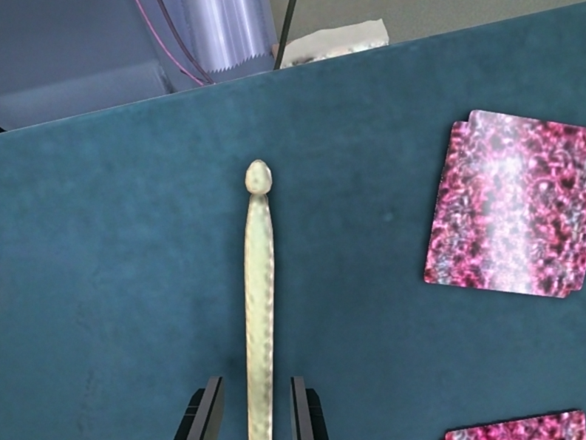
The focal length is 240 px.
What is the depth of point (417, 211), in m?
0.138
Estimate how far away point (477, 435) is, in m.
0.148
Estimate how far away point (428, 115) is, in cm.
13.3
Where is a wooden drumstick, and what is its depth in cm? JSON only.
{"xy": [261, 384], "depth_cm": 13.0}
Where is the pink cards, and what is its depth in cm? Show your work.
Pixel: (501, 182)
Endpoints: (509, 291), (538, 119)
Apparent size = √((538 − 509)² + (291 − 119)²) = 174 px
Physical size ≈ 9.7 cm
Depth = focal length × physical size ÷ apparent size = 240 × 9.7 ÷ 174 = 13.4 cm
